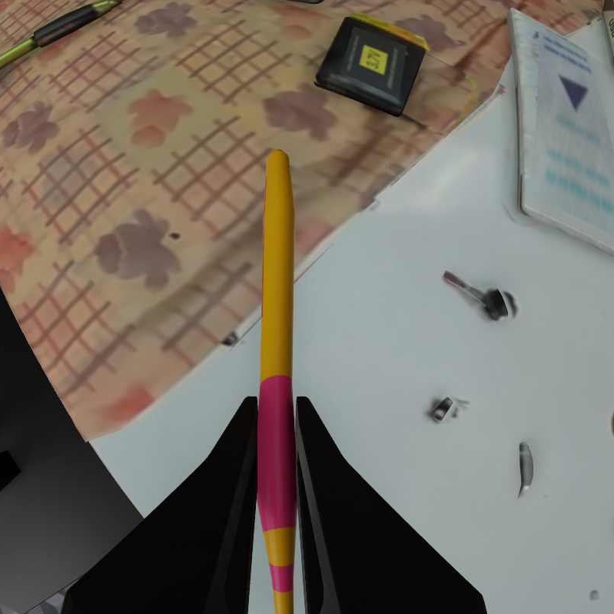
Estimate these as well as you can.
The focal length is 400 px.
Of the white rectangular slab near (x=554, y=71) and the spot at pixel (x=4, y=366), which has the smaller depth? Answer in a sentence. Out of the white rectangular slab near (x=554, y=71) and the spot at pixel (x=4, y=366), closest to the camera is the white rectangular slab near (x=554, y=71).
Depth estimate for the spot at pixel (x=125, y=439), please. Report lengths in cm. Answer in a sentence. Seen from the camera, the spot at pixel (x=125, y=439) lies at a depth of 15 cm.
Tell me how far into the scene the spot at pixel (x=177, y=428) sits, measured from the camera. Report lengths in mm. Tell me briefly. The depth of the spot at pixel (x=177, y=428) is 157 mm.
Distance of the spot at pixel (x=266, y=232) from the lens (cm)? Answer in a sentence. In this image, the depth of the spot at pixel (x=266, y=232) is roughly 11 cm.
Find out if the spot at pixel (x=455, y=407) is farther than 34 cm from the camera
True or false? False
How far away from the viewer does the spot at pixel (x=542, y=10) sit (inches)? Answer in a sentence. In camera coordinates, the spot at pixel (x=542, y=10) has a depth of 9 in.
